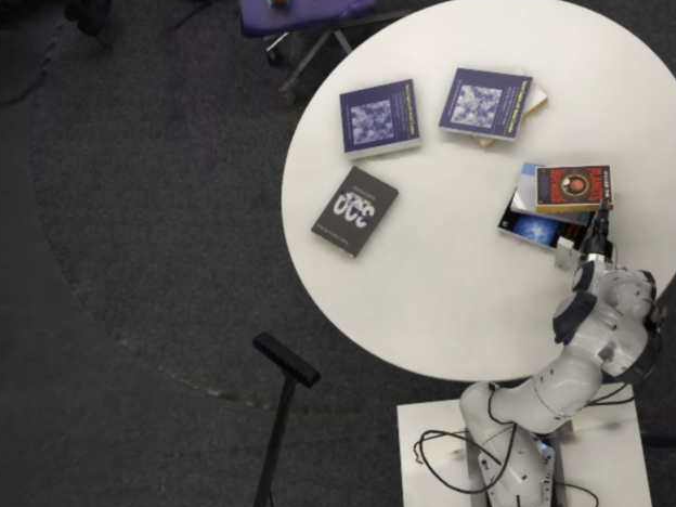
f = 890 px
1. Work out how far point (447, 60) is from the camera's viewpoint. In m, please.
2.71 meters.
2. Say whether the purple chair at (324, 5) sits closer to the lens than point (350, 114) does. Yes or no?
No.
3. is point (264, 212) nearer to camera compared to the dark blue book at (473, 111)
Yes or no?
No.
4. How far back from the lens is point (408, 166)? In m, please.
2.63 meters.
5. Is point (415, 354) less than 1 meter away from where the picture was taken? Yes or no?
No.
